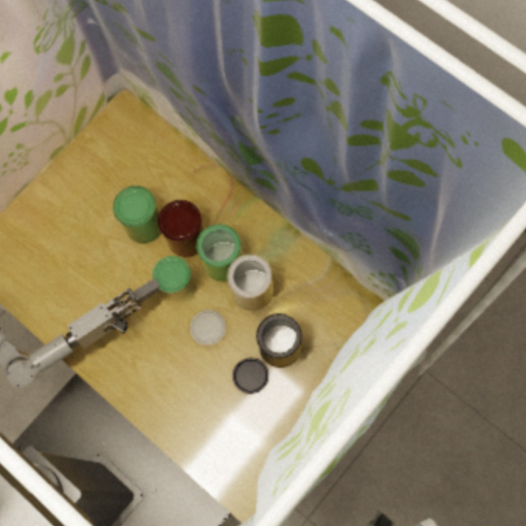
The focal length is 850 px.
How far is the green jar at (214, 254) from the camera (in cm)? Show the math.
True span ≈ 9.6 cm
Edge pixels: (201, 260), (240, 244)
Span in pixels = √((240 − 201)² + (260 − 244)²) = 42 px
Depth = focal length × true span ÷ span in pixels = 850 × 9.6 ÷ 42 = 194.3 cm
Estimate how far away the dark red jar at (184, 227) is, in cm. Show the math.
True span ≈ 9.9 cm
Edge pixels: (162, 235), (203, 221)
Span in pixels = √((203 − 162)² + (235 − 221)²) = 43 px
Depth = focal length × true span ÷ span in pixels = 850 × 9.9 ÷ 43 = 195.7 cm
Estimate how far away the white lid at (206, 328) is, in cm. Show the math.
True span ≈ 8.6 cm
Edge pixels: (195, 340), (220, 315)
Span in pixels = √((220 − 195)² + (340 − 315)²) = 35 px
Depth = focal length × true span ÷ span in pixels = 850 × 8.6 ÷ 35 = 208.9 cm
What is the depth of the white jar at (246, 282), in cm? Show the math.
True span ≈ 10.2 cm
Edge pixels: (228, 282), (272, 282)
Span in pixels = 272 − 228 = 44 px
Depth = focal length × true span ÷ span in pixels = 850 × 10.2 ÷ 44 = 197.0 cm
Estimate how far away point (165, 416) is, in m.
2.007
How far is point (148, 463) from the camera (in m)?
2.277
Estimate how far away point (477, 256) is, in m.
0.988
